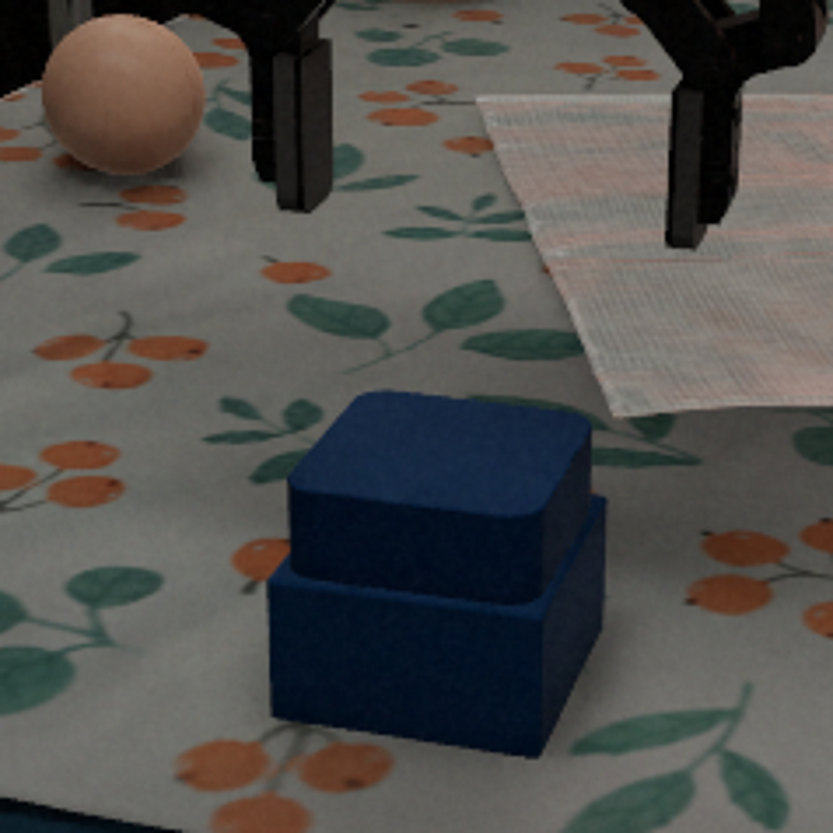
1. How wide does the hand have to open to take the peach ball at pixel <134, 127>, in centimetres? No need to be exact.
6
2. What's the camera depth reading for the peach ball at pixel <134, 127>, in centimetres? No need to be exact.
84
